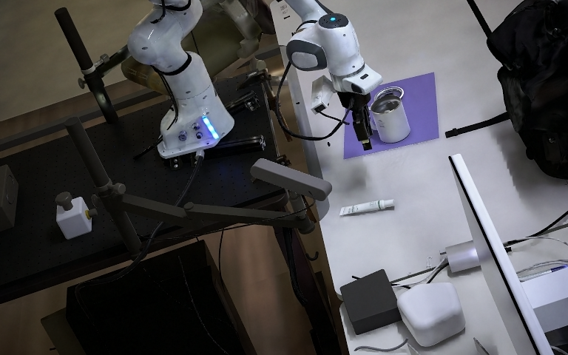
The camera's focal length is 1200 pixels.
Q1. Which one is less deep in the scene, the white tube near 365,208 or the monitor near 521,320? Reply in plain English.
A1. Of the white tube near 365,208 and the monitor near 521,320, nearest the camera position is the monitor.

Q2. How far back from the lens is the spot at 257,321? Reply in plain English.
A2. The distance between the lens and the spot at 257,321 is 3.94 meters.

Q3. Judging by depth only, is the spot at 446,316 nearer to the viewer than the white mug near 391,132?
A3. Yes

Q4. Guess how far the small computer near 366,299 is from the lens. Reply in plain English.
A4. Looking through the camera, the small computer near 366,299 is about 2.68 meters away.

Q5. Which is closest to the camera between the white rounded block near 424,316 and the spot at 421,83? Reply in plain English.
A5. Of the white rounded block near 424,316 and the spot at 421,83, the shallower in depth is the white rounded block near 424,316.

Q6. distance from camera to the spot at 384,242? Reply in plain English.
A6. The distance from the camera to the spot at 384,242 is 2.89 meters.

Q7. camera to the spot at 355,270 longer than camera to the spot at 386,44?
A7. No

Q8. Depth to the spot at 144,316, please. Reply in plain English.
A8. The distance from the camera to the spot at 144,316 is 3.35 meters.

